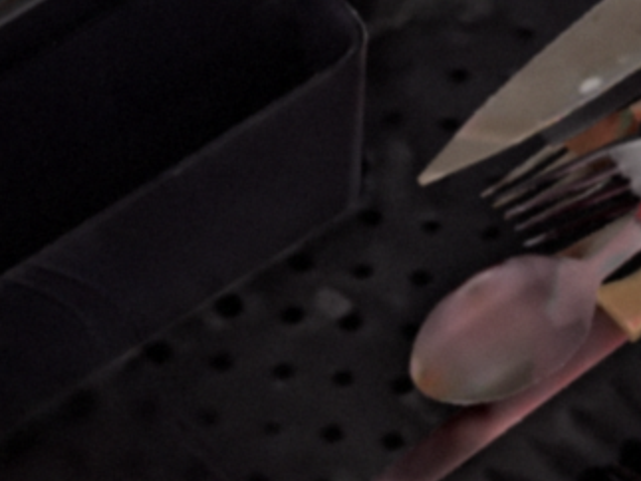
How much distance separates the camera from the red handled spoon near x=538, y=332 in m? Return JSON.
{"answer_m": 0.884}

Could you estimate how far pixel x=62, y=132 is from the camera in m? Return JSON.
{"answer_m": 0.881}

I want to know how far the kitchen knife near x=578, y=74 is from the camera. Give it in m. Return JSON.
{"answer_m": 0.760}

